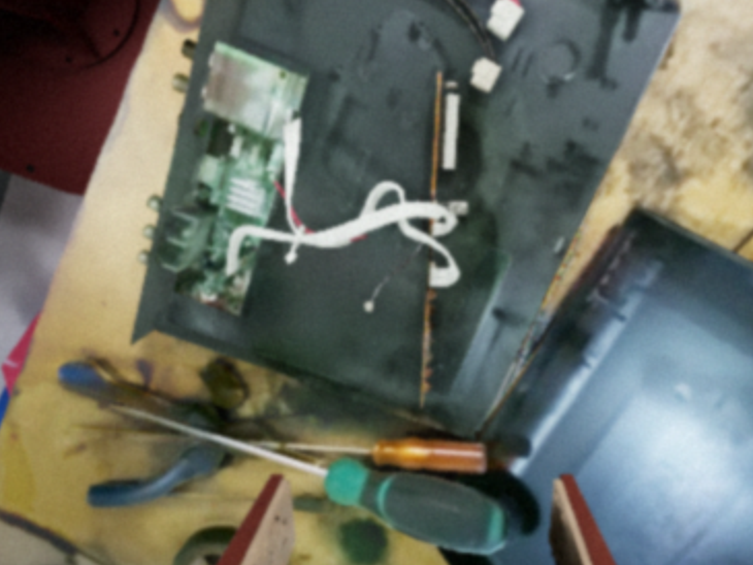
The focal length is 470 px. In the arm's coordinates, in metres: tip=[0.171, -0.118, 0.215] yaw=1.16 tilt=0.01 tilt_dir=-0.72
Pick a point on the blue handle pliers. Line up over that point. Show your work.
Blue handle pliers: at (75, 368)
Spot straight below the gripper: (433, 315)
Gap right in the picture ≈ -0.230 m
Gap up in the picture ≈ -0.035 m
Picture right, in the arm's axes = (cos(yaw), sin(yaw)) = (cos(1.16), sin(1.16)) = (0.399, 0.917)
Picture up, in the arm's axes = (-sin(yaw), cos(yaw)) = (-0.917, 0.399)
Move = gap right × picture right + gap up × picture up = -0.230 × (0.399, 0.917) + (-0.035) × (-0.917, 0.399) = (-0.060, -0.225) m
Goal = tip + move = (0.171, -0.118) + (-0.060, -0.225) = (0.111, -0.343) m
Length of the move = √((-0.060)² + (-0.225)²) = 0.233 m
Lined up to begin with (within 0.02 m)? 0.233 ≥ 0.02, so no
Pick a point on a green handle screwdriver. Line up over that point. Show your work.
Green handle screwdriver: at (397, 502)
Spot straight below the gripper: (433, 315)
Gap right in the picture ≈ -0.022 m
Gap up in the picture ≈ -0.108 m
Picture right, in the arm's axes = (cos(yaw), sin(yaw)) = (cos(1.16), sin(1.16)) = (0.399, 0.917)
Picture up, in the arm's axes = (-sin(yaw), cos(yaw)) = (-0.917, 0.399)
Move = gap right × picture right + gap up × picture up = -0.022 × (0.399, 0.917) + (-0.108) × (-0.917, 0.399) = (0.090, -0.063) m
Goal = tip + move = (0.171, -0.118) + (0.090, -0.063) = (0.261, -0.181) m
Length of the move = √(0.090² + (-0.063)²) = 0.110 m
Lined up to begin with (within 0.02 m)? 0.110 ≥ 0.02, so no
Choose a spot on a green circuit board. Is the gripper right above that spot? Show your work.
Green circuit board: at (240, 83)
Spot straight below the gripper: (433, 315)
Gap right in the picture ≈ -0.095 m
Gap up in the picture ≈ 0.131 m
Picture right, in the arm's axes = (cos(yaw), sin(yaw)) = (cos(1.16), sin(1.16)) = (0.399, 0.917)
Picture up, in the arm's axes = (-sin(yaw), cos(yaw)) = (-0.917, 0.399)
Move = gap right × picture right + gap up × picture up = -0.095 × (0.399, 0.917) + 0.131 × (-0.917, 0.399) = (-0.158, -0.035) m
Goal = tip + move = (0.171, -0.118) + (-0.158, -0.035) = (0.013, -0.153) m
Length of the move = √((-0.158)² + (-0.035)²) = 0.162 m
Lined up (within 0.02 m)? 0.162 ≥ 0.02, so no
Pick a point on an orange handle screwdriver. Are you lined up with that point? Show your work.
Orange handle screwdriver: at (465, 454)
Spot straight below the gripper: (433, 315)
Gap right in the picture ≈ 0.020 m
Gap up in the picture ≈ -0.083 m
Picture right, in the arm's axes = (cos(yaw), sin(yaw)) = (cos(1.16), sin(1.16)) = (0.399, 0.917)
Picture up, in the arm's axes = (-sin(yaw), cos(yaw)) = (-0.917, 0.399)
Move = gap right × picture right + gap up × picture up = 0.020 × (0.399, 0.917) + (-0.083) × (-0.917, 0.399) = (0.084, -0.015) m
Goal = tip + move = (0.171, -0.118) + (0.084, -0.015) = (0.255, -0.133) m
Length of the move = √(0.084² + (-0.015)²) = 0.085 m
Lined up (within 0.02 m)? 0.085 ≥ 0.02, so no
